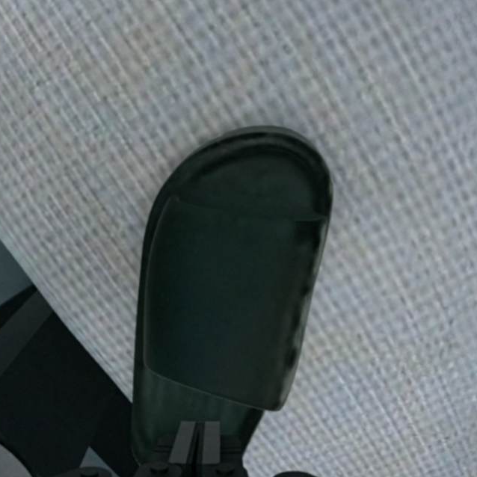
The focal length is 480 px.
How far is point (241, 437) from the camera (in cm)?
33.5
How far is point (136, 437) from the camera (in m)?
0.345
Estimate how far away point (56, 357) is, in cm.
54.8
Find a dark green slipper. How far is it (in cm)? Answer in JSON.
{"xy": [210, 348], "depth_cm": 25.6}
